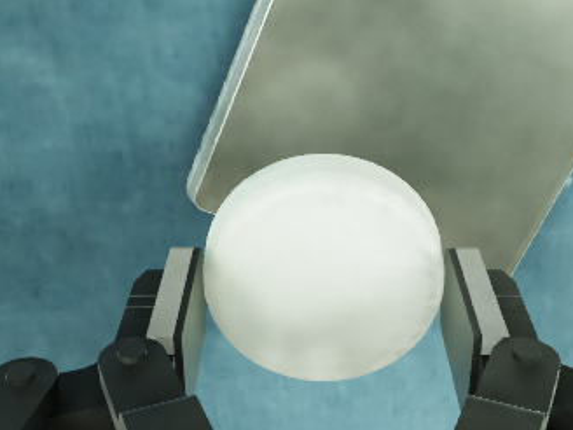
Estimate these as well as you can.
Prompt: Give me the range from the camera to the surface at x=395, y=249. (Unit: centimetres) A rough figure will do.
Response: Its depth is about 20 centimetres.

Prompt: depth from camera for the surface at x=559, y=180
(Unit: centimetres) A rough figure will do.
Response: Somewhere near 27 centimetres.

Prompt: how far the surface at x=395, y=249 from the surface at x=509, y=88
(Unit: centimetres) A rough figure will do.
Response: They're about 8 centimetres apart.

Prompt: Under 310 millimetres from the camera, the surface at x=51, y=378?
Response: yes

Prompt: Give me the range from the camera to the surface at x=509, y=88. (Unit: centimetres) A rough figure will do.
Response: The surface at x=509, y=88 sits about 25 centimetres away.

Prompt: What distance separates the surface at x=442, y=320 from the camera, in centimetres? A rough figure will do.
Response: About 20 centimetres.

